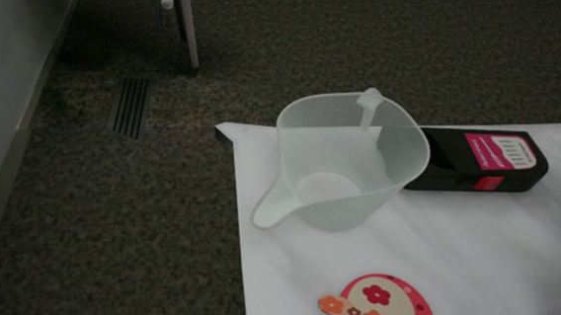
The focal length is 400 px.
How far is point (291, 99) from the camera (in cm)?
192.0
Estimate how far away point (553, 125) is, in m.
0.698
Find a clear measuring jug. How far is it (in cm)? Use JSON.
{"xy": [321, 163], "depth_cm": 58.6}
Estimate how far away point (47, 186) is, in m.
1.516
